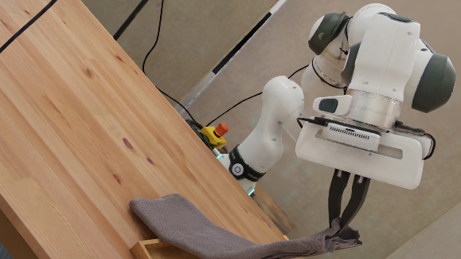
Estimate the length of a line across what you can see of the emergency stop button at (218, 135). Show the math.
Actual size ≈ 7.5 cm
Endpoints: (213, 126), (224, 145)
Size in the image = √((224 - 213)² + (145 - 126)²) = 22 px
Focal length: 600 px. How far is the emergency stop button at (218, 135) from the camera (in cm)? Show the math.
Depth = focal length · actual size / size in the image = 600 · 7.5 / 22 = 204.5 cm
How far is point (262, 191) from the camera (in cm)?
206.3
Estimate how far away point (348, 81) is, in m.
1.01
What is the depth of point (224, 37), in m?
2.16
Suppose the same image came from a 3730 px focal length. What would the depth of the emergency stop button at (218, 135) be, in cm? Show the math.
Depth = focal length · actual size / size in the image = 3730 · 7.5 / 22 = 1271.6 cm
